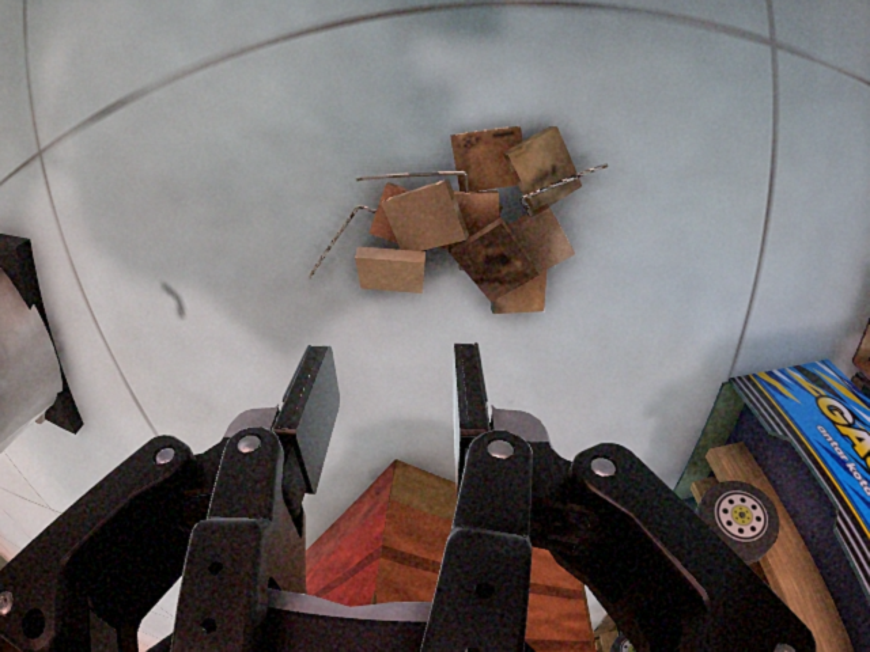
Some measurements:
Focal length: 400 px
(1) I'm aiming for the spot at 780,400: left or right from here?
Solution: right
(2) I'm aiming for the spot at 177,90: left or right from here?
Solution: left
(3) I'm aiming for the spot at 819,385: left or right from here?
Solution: right
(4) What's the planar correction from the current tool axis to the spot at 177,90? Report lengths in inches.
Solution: 4.1 to the left, 3.9 up
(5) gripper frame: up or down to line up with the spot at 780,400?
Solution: down
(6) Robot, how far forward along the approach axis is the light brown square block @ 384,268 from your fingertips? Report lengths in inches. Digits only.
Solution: 2.3
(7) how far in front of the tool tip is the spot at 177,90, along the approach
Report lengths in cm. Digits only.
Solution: 7.2
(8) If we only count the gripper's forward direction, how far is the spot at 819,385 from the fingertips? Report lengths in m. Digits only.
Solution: 0.046
